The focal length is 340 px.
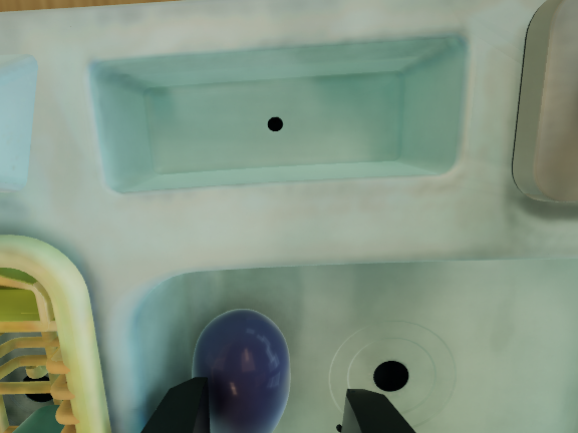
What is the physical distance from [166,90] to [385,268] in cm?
12.0

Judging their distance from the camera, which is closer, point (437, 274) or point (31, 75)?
point (31, 75)

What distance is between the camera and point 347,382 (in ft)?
0.57

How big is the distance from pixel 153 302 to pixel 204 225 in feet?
0.14

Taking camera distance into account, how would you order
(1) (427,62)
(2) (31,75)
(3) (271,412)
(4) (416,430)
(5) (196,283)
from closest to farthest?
(2) (31,75) < (1) (427,62) < (3) (271,412) < (5) (196,283) < (4) (416,430)

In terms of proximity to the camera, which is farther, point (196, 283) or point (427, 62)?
point (196, 283)

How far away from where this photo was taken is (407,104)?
12.0 cm

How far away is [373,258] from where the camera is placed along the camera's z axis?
0.10m

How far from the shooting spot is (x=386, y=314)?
0.547ft

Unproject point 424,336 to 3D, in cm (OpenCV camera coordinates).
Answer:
(6.6, 5.9, 17.2)

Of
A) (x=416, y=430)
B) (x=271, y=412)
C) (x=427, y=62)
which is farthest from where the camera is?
(x=416, y=430)

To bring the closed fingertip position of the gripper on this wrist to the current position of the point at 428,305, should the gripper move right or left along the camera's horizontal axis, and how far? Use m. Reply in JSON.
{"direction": "right", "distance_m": 0.071}

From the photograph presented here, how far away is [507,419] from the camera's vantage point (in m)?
0.18

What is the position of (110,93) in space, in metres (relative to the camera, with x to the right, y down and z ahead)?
(-0.050, -0.035, 0.093)

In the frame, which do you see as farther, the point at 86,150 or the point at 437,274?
the point at 437,274

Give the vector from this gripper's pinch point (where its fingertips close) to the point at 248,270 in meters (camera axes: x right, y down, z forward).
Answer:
(-0.014, -0.044, 0.033)

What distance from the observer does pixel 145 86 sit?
0.11 metres

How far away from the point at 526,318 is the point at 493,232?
4.09 inches

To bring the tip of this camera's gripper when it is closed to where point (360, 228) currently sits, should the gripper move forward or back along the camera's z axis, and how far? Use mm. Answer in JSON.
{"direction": "back", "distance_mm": 29}

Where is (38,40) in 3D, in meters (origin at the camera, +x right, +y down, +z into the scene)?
(-0.061, -0.043, 0.079)

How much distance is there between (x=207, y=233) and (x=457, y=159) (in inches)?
2.73

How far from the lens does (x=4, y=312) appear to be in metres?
0.10

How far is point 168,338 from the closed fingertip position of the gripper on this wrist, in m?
0.05

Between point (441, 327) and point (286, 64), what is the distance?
0.14 m

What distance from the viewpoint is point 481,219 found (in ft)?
0.32

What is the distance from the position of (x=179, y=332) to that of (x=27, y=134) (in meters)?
0.09

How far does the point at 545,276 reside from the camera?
16.7 centimetres
